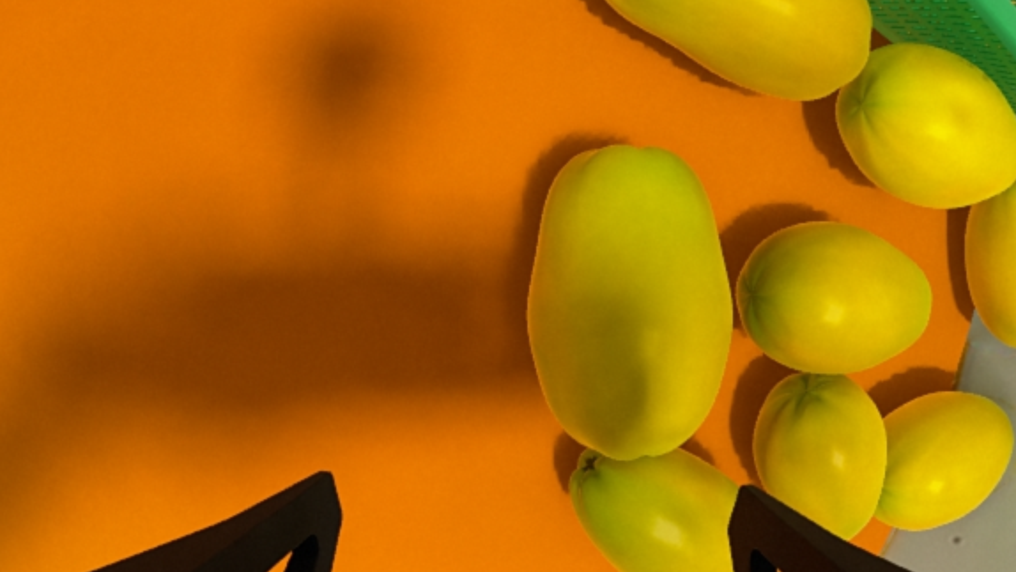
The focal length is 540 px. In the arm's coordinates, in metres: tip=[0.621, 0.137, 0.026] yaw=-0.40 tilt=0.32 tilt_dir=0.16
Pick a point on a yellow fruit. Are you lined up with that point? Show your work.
Yellow fruit: pixel (947, 466)
Spot straight below the gripper: (467, 361)
Offset right in the image ~ 0.229 m
Offset up in the image ~ -0.050 m
Image right, in the arm's axes = (cos(yaw), sin(yaw)) = (cos(-0.40), sin(-0.40)) = (0.921, -0.389)
Image up, in the arm's axes = (-sin(yaw), cos(yaw)) = (0.389, 0.921)
Move = offset right * image right + offset up * image up = 0.229 * (0.921, -0.389) + (-0.050) * (0.389, 0.921) = (0.191, -0.135) m
Target = tip + move = (0.621, 0.137) + (0.191, -0.135) = (0.812, 0.002) m
Length of the move = sqrt(0.191**2 + (-0.135)**2) = 0.234 m
Lined up (within 0.02 m)? 0.234 >= 0.02, so no
